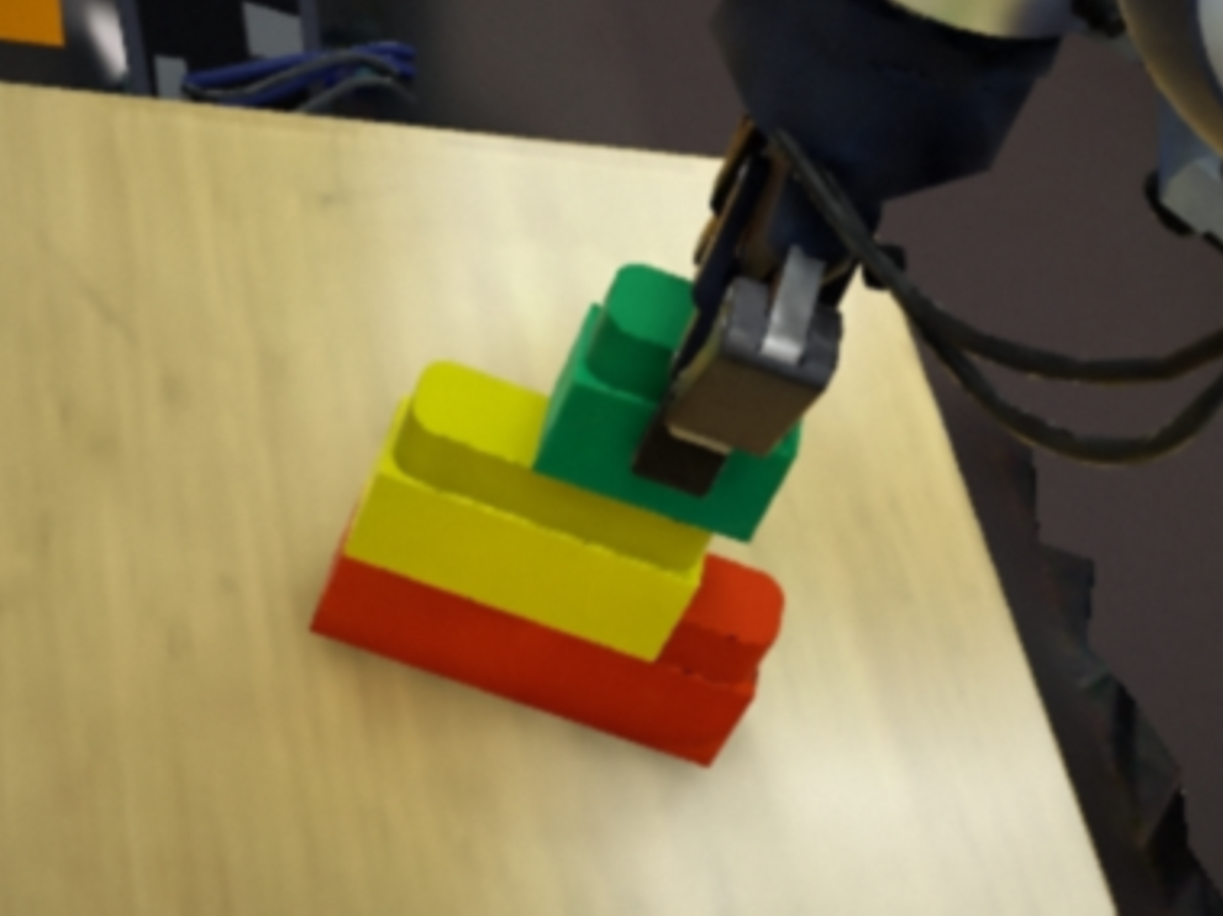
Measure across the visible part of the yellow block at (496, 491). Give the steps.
Physical size ≈ 9.5 cm
Edges: (379, 451), (703, 564)
Size in the image = √((703 - 379)² + (564 - 451)²) = 343 px
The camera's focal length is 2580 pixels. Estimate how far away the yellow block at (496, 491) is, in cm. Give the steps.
Distance from the camera = focal length × physical size / size in the image = 2580 × 9.5 / 343 = 71.5 cm
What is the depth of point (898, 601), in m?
0.852
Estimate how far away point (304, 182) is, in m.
0.879
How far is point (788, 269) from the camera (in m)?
0.598
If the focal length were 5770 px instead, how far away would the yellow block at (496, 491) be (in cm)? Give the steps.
Distance from the camera = focal length × physical size / size in the image = 5770 × 9.5 / 343 = 159.8 cm
